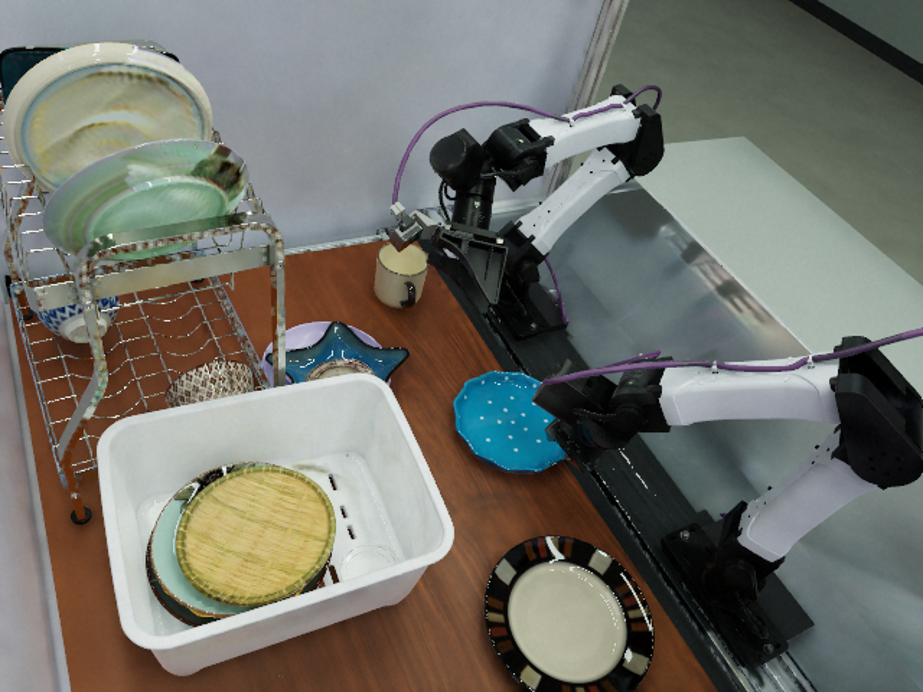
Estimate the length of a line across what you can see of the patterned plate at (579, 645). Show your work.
Actual span ≈ 22.4 cm
Edge pixels: (484, 613), (650, 613)
Span in the image = 650 - 484 = 166 px
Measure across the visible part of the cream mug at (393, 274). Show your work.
Actual span ≈ 8.4 cm
Edge pixels: (376, 272), (425, 279)
Span in the image = sqrt((425 - 376)^2 + (279 - 272)^2) = 49 px
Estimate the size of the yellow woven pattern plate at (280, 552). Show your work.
Actual span ≈ 17.8 cm
Edge pixels: (175, 536), (334, 536)
Span in the image = 334 - 175 = 159 px
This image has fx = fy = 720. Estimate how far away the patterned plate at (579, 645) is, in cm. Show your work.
Depth = focal length * actual span / span in the image = 720 * 22.4 / 166 = 97.2 cm
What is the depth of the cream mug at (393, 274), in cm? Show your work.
Depth = focal length * actual span / span in the image = 720 * 8.4 / 49 = 123.4 cm
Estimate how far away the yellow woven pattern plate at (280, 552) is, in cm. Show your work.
Depth = focal length * actual span / span in the image = 720 * 17.8 / 159 = 80.6 cm
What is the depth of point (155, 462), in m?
0.884
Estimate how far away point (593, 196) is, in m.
1.211
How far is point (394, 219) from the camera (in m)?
1.487
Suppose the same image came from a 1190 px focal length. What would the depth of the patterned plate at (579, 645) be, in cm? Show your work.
Depth = focal length * actual span / span in the image = 1190 * 22.4 / 166 = 160.6 cm
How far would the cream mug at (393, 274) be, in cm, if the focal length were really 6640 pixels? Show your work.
Depth = focal length * actual span / span in the image = 6640 * 8.4 / 49 = 1138.3 cm
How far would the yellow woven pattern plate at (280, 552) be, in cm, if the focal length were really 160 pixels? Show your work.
Depth = focal length * actual span / span in the image = 160 * 17.8 / 159 = 17.9 cm
